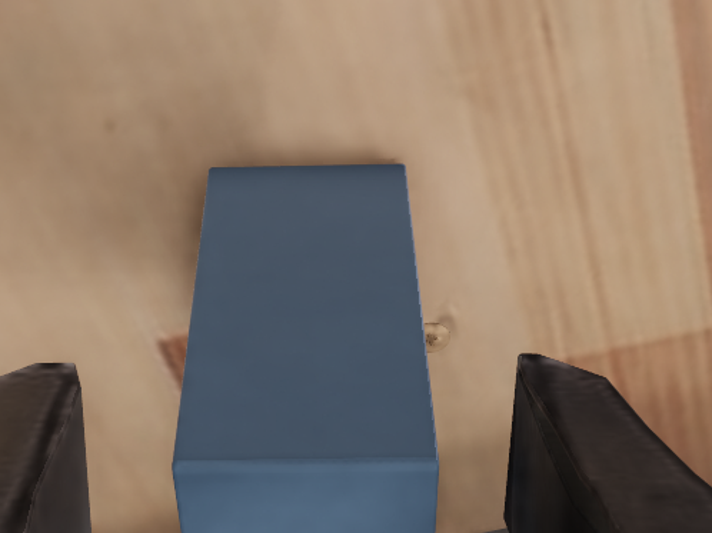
Q: distance between the surface at (511, 202) and the blue arch block at (340, 483)?
6.8 centimetres
The blue arch block at (340, 483) and the surface at (662, 435): how much farther off is the second one?
8.6 centimetres
What depth does the camera see the surface at (405, 473) at?
13.2 centimetres
Along the viewing direction, how far away is the surface at (665, 437)?
21.9 centimetres
Not the pixel distance, the real one: how far is the surface at (662, 435) from the surface at (665, 437)?
0.1 centimetres
